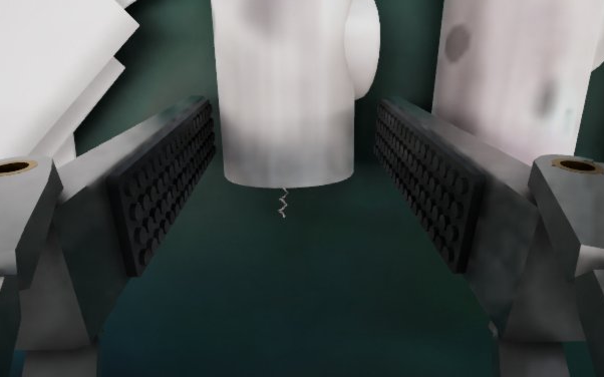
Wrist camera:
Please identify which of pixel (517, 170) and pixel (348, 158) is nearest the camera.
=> pixel (517, 170)
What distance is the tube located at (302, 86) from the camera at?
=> ~10.3 cm
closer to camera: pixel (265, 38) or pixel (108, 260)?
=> pixel (108, 260)
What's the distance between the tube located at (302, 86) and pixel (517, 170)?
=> ~6.0 cm
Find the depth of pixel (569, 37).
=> ~10.0 cm
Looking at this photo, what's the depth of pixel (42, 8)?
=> ~11.2 cm
